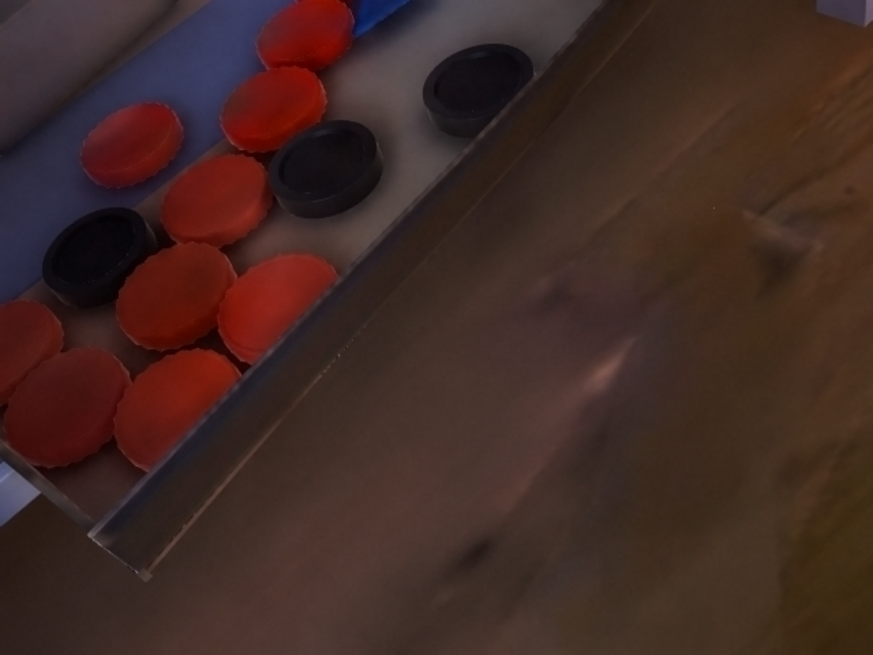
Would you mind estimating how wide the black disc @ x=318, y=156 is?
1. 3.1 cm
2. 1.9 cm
1
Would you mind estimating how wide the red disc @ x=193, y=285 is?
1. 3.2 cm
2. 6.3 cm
1
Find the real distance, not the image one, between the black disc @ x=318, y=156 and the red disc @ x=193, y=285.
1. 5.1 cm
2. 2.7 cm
1
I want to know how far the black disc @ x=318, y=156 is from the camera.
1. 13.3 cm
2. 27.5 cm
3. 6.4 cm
2
